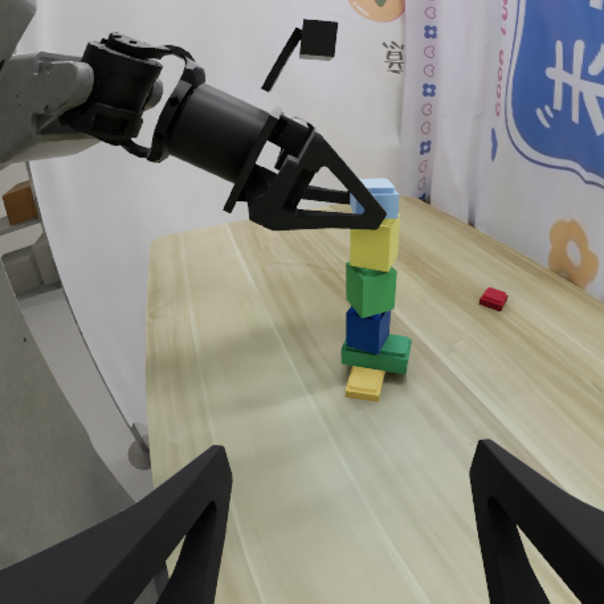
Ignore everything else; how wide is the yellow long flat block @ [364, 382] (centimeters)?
3.1 cm.

